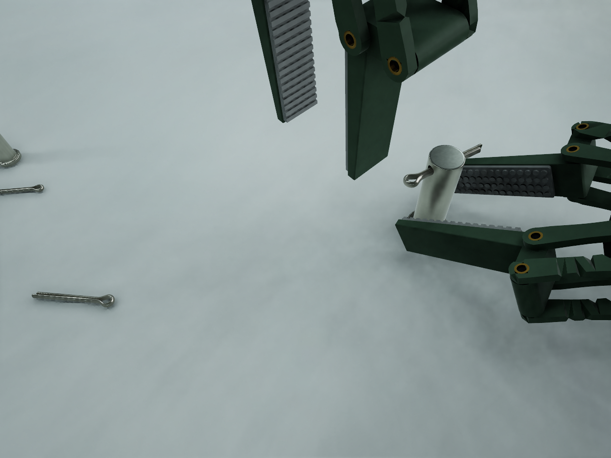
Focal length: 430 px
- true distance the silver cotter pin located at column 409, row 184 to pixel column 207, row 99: 224 millimeters
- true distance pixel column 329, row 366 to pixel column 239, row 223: 117 millimeters
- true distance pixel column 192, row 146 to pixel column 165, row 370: 180 millimeters
